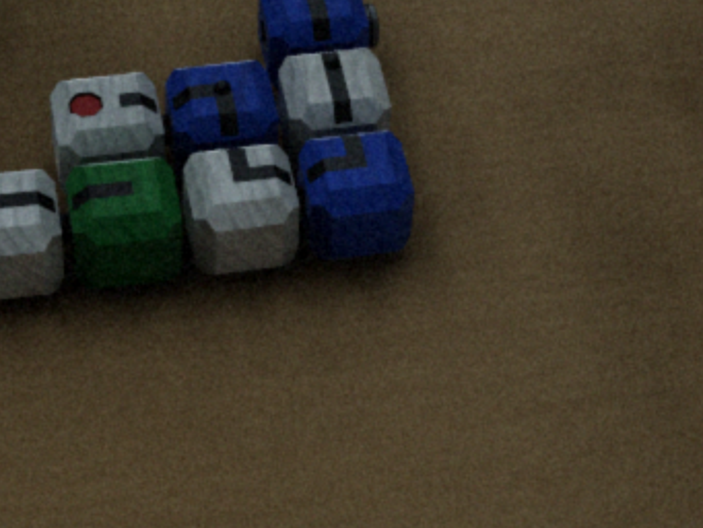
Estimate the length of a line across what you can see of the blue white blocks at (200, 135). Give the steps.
Real span ≈ 9.3 cm
Edges: (55, 160), (389, 104)
Span in pixels = sqrt((389 - 55)^2 + (160 - 104)^2) = 339 px
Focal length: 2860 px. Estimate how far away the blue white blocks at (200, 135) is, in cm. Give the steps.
Depth = focal length * real span / span in pixels = 2860 * 9.3 / 339 = 78.5 cm
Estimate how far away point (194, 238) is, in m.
0.781
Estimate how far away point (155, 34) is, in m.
0.852
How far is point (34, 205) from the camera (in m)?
0.765
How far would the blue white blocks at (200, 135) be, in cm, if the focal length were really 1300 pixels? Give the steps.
Depth = focal length * real span / span in pixels = 1300 * 9.3 / 339 = 35.7 cm
